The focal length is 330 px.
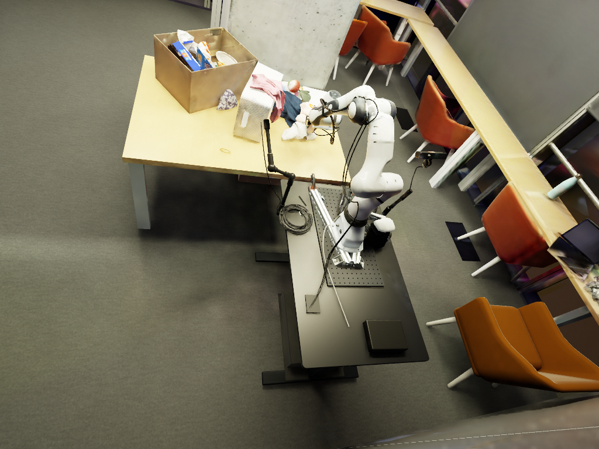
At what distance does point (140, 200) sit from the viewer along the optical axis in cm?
199.4

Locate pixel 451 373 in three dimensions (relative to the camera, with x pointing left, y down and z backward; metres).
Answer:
(-1.068, 1.048, -2.317)

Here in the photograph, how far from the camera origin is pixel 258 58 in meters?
2.23

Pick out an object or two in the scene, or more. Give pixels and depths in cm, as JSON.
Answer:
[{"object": "chair", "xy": [512, 358], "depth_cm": 177.2}, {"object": "laptop", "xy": [571, 259], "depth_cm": 221.1}, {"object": "pink cloth", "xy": [265, 84], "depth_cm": 178.3}]

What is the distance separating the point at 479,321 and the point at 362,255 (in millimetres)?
938

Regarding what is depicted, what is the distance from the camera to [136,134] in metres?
1.73

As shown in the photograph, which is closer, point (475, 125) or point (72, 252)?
point (72, 252)

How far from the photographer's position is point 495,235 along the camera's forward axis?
2.68m

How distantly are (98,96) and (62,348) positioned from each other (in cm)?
207.3

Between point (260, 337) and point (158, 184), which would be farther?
point (158, 184)

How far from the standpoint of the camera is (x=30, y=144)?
233.5cm

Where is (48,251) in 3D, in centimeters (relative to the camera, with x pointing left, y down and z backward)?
(149.4, 16.2, -197.0)

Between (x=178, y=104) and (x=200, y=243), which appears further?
(x=200, y=243)

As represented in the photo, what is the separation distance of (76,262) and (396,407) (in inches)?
84.68

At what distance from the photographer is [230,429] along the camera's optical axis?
1.74 m

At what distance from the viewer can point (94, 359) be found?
173.8 centimetres

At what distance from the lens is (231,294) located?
7.086 ft

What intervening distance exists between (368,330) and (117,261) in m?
1.58
